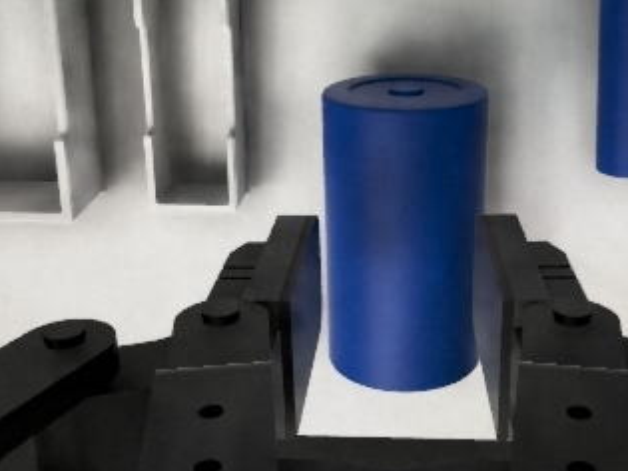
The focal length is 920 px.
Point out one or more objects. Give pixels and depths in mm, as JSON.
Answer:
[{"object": "thick blue cylinder", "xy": [413, 168], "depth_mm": 166}]

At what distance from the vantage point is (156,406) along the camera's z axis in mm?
91

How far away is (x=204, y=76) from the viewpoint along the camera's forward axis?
0.646 feet

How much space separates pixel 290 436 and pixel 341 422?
0.310 ft

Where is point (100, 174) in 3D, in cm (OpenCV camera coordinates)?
(-4.7, -1.3, 20.6)

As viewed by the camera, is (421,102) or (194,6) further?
(194,6)

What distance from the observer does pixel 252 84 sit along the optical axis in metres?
0.20

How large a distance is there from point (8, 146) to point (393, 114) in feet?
0.30

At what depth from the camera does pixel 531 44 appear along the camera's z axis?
188 millimetres

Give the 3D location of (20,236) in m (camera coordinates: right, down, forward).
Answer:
(-0.066, 0.000, 0.215)

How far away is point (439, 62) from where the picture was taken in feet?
0.63

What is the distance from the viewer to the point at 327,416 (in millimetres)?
225

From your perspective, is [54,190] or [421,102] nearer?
[421,102]

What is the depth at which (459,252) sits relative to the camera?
0.17 meters

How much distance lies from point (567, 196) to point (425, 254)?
0.05 metres

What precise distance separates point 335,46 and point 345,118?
0.03 metres

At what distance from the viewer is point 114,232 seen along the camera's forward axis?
8.37 inches
